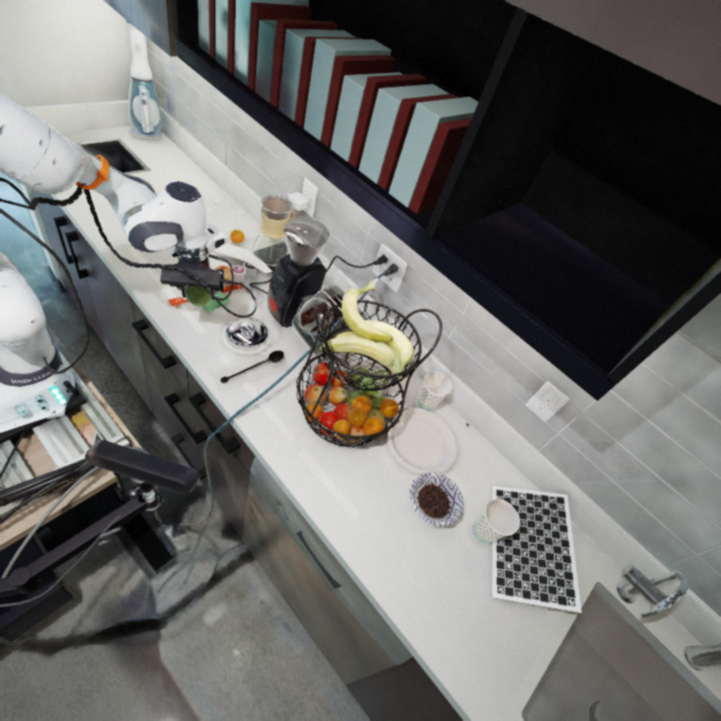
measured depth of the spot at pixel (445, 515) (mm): 1181
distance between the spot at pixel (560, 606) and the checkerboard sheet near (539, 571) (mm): 86
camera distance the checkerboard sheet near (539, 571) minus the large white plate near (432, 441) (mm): -225
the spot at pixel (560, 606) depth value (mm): 1039
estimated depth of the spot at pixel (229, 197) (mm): 1874
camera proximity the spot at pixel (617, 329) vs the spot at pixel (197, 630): spot at pixel (617, 329)
